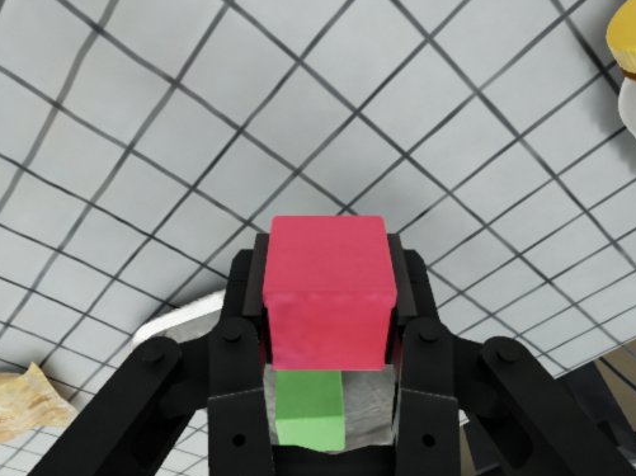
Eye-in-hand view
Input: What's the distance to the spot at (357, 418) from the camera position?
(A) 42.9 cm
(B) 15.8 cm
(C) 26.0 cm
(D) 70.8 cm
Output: (A)
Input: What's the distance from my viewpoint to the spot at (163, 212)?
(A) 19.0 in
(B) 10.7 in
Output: (B)
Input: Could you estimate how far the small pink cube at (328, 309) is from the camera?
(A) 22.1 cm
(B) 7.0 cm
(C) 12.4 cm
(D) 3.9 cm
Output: (C)
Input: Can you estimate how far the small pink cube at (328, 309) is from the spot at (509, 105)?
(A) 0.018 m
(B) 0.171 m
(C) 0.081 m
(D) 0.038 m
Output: (B)
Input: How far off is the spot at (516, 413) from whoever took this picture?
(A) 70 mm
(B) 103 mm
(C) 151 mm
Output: (B)
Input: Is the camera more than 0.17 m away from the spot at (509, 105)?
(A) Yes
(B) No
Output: (A)
